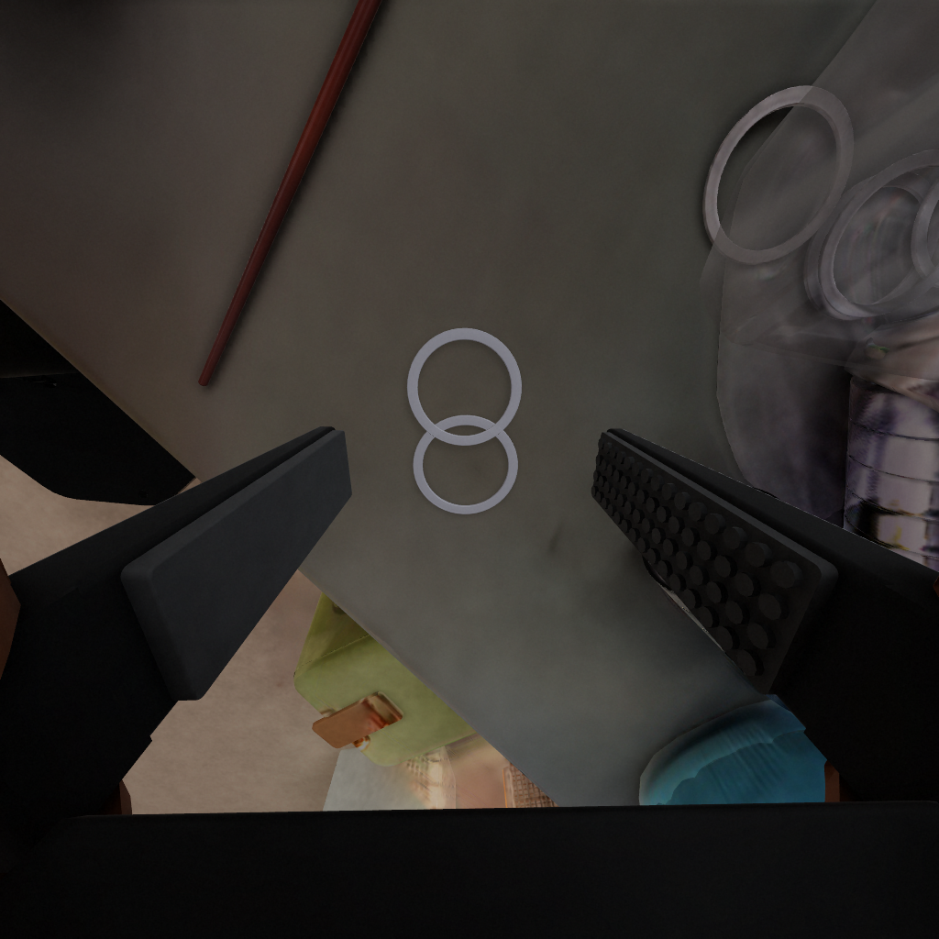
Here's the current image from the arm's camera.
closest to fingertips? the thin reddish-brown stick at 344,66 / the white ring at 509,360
white ring
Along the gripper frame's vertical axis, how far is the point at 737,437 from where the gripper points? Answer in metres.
0.016 down
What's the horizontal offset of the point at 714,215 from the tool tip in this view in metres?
0.110 right
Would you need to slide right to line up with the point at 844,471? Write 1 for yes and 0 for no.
1
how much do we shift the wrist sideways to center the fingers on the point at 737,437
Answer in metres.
0.151 right
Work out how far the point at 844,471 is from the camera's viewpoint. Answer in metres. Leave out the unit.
0.194
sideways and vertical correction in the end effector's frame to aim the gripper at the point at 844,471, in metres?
0.219 right, 0.036 down
